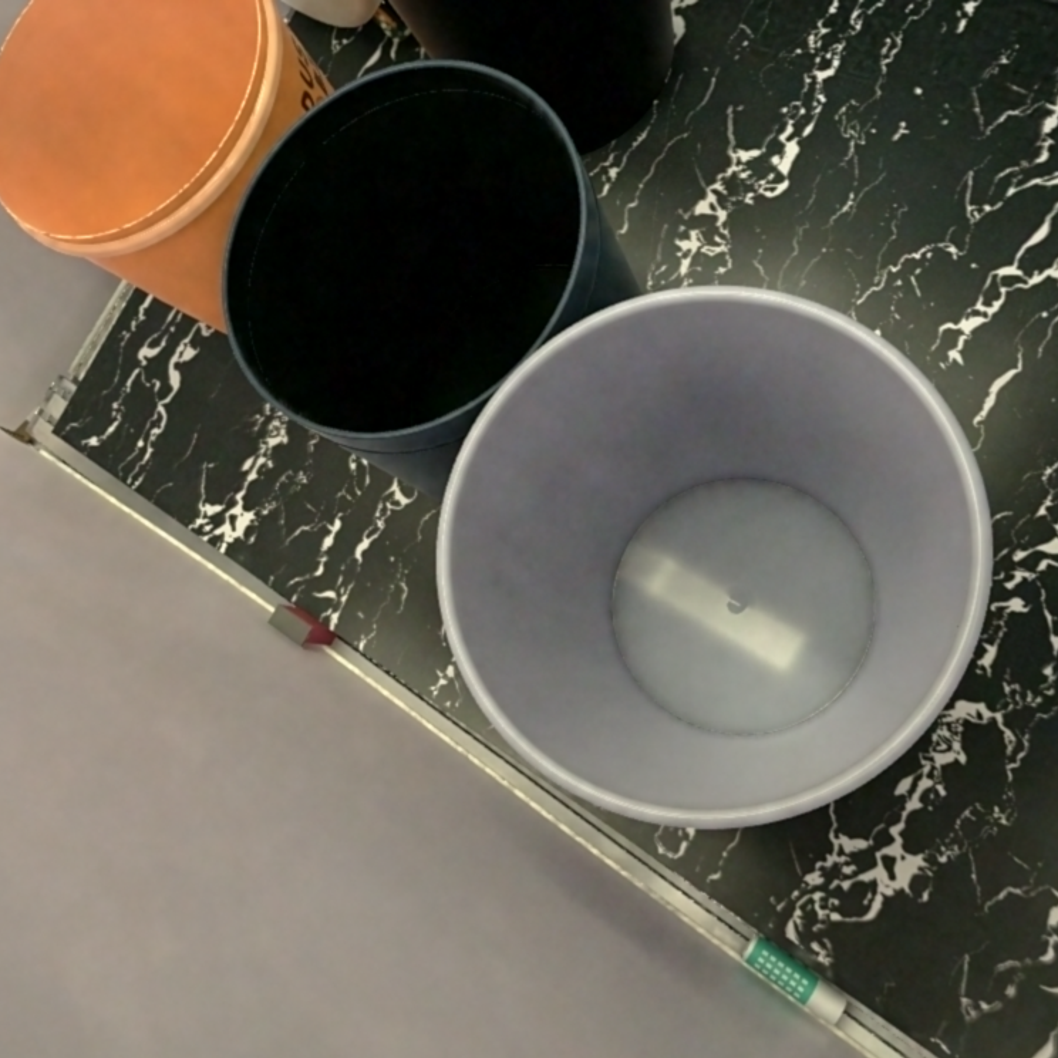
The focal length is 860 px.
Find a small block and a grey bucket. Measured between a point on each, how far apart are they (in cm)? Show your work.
Small block: pixel (289, 620), depth ~ 72.7 cm
Grey bucket: pixel (728, 588), depth ~ 64.2 cm
Offset in the image plane ~ 35.2 cm
Depth offset = 72.7 - 64.2 = 8.5 cm
Straight-line distance = sqrt(offset in the image plane**2 + depth offset**2) = sqrt(35.2**2 + 8.5**2) = 36.2 cm
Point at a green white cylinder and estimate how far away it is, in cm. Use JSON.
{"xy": [821, 1003], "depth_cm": 58.0}
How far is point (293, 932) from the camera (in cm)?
33.5
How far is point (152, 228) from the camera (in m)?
0.563
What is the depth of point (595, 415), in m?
0.497
